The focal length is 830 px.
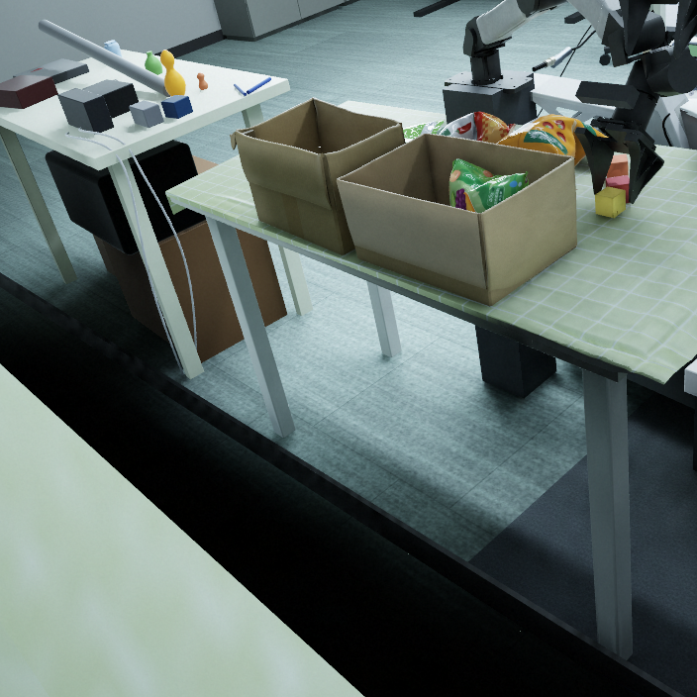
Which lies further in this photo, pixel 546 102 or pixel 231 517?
pixel 231 517

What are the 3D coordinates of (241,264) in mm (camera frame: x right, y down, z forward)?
(-252, -196, 1952)

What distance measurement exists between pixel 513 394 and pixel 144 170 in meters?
1.170

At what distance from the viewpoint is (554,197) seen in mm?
1206

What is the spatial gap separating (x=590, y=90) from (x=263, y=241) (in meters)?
1.486

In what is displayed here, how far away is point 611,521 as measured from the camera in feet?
4.211

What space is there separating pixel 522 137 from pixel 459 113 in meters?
0.392

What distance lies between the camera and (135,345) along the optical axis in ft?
9.172

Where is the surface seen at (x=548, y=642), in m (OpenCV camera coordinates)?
(0.371, 0.544, 1.546)

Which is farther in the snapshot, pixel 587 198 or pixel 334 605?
pixel 334 605

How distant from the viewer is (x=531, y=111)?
182.2cm

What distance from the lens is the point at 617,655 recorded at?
1.418 meters

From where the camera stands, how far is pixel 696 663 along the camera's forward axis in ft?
4.795

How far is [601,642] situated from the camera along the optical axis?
148.0cm

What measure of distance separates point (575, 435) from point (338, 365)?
747 mm

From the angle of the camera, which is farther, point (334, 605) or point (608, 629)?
point (334, 605)

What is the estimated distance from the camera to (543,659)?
1.529m
